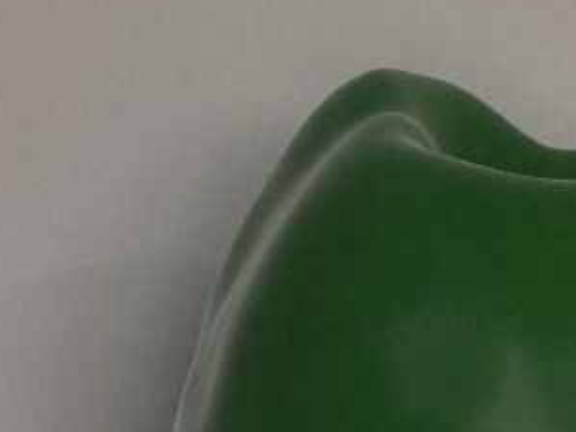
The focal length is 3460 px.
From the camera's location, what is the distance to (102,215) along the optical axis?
419mm

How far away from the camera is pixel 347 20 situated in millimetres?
428

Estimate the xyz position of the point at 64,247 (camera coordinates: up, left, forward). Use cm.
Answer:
(-0.4, 2.7, 41.8)

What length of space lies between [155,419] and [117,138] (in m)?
0.04

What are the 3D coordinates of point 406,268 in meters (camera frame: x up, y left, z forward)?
(-0.005, -0.011, 0.326)

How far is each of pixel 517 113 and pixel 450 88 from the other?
0.182 ft

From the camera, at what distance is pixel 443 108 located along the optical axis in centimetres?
36.7

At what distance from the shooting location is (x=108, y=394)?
0.41 meters

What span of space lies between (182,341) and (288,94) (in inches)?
1.33

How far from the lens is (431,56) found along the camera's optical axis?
1.403 ft

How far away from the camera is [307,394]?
0.33m

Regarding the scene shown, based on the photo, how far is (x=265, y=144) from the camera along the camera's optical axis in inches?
16.66

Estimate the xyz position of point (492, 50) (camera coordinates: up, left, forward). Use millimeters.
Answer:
(20, -25, 428)

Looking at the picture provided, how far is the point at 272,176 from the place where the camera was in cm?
36.2

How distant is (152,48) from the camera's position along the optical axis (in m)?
0.43
